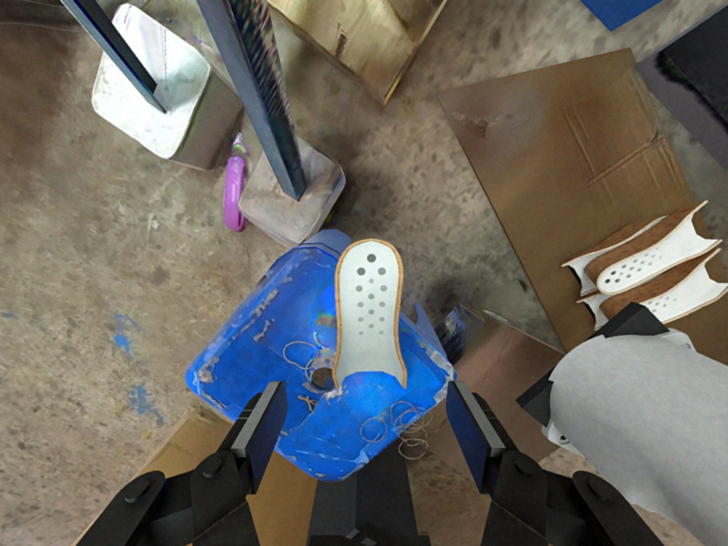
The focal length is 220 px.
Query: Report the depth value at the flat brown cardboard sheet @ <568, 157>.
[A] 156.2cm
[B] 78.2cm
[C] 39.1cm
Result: [C] 39.1cm
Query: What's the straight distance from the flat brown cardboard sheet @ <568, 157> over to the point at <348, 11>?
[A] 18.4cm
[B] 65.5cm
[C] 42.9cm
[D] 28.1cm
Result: [C] 42.9cm
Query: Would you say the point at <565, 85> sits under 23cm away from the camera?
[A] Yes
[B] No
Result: [B] No
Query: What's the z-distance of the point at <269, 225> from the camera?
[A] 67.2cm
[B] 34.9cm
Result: [B] 34.9cm
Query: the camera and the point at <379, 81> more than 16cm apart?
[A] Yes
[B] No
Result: [A] Yes
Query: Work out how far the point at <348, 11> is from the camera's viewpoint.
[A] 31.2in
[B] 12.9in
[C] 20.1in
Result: [B] 12.9in
